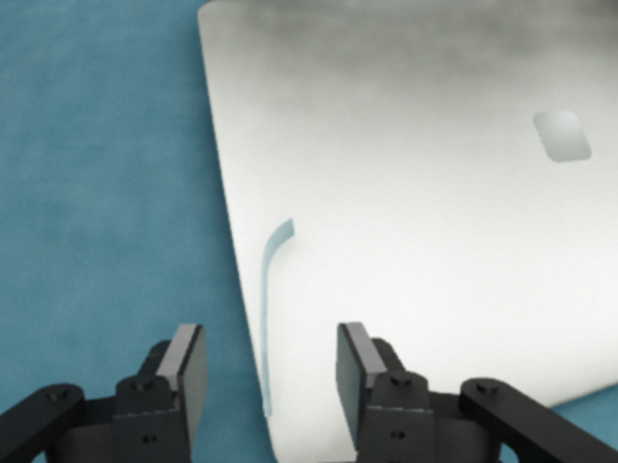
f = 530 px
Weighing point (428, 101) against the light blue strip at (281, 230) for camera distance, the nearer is the light blue strip at (281, 230).
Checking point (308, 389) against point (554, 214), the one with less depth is point (308, 389).
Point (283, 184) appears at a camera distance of 0.203m.
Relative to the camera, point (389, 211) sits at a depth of 0.201m.
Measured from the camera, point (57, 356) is 0.184m away.
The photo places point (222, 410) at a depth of 0.182m.
